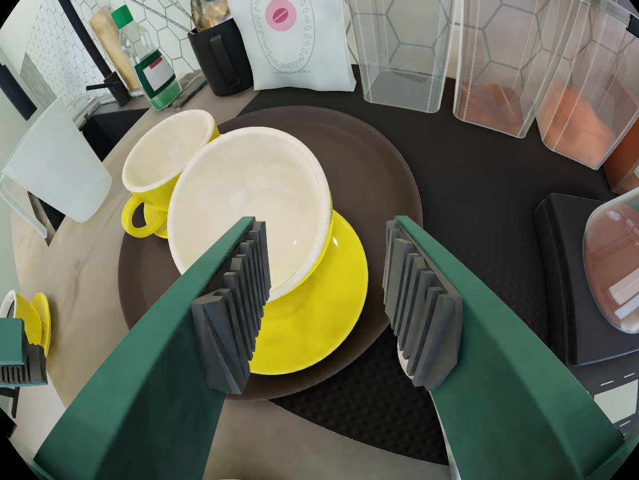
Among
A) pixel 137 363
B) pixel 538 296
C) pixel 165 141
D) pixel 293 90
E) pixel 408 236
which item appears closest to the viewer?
pixel 137 363

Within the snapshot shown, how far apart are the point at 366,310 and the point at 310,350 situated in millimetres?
44

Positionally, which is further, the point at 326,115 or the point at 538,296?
the point at 326,115

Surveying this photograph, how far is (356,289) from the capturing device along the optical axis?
0.505 ft

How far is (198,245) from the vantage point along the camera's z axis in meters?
0.15

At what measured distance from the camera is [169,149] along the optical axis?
22.4cm

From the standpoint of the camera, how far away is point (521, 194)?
7.16 inches

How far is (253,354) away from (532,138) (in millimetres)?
335

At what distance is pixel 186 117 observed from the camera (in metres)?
0.20

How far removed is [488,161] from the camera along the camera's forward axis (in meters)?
0.20

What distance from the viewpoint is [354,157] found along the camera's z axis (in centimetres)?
22.4

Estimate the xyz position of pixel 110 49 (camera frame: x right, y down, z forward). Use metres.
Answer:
(-0.555, -0.489, 0.398)

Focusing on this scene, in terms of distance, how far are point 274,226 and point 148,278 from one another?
0.14 meters

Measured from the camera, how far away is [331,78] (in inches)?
10.84

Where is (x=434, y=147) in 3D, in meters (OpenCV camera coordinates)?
(0.109, -0.086, 0.221)

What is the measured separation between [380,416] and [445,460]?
56 millimetres

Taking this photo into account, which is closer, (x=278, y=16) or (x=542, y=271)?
(x=542, y=271)
